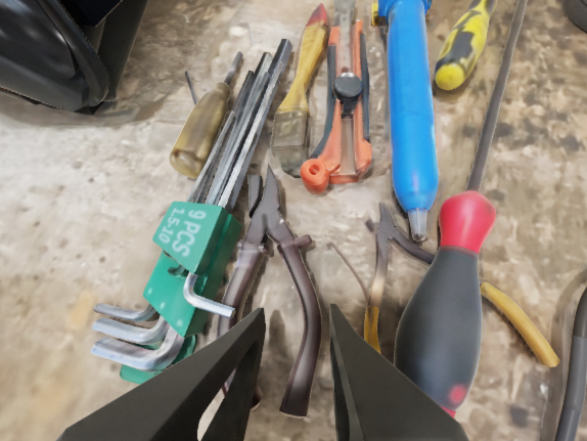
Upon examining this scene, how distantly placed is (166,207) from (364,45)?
6.96 inches

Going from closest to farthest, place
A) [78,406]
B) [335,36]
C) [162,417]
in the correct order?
[162,417], [78,406], [335,36]

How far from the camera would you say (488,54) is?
6.95 inches

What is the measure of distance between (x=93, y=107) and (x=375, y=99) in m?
0.204

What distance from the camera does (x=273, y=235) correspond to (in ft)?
0.446

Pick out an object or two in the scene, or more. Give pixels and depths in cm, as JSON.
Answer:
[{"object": "yellow handled brush", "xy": [290, 137], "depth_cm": 16.0}, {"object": "dark red pliers", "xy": [241, 276], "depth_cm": 12.8}]

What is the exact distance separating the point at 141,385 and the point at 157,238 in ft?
0.288

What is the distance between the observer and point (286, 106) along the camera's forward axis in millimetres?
169

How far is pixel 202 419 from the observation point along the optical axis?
12.0cm

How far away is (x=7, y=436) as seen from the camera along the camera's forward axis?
0.133 meters

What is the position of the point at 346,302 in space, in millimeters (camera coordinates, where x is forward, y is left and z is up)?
(128, -33, -48)

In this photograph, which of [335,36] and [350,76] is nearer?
[350,76]

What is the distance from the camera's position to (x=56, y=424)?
131mm

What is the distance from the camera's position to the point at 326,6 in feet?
0.718

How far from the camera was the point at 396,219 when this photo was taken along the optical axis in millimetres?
141

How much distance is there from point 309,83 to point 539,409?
0.241 metres

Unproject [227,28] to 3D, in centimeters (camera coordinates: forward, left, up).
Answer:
(22.4, 4.9, 15.8)

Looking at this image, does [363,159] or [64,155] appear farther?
[64,155]
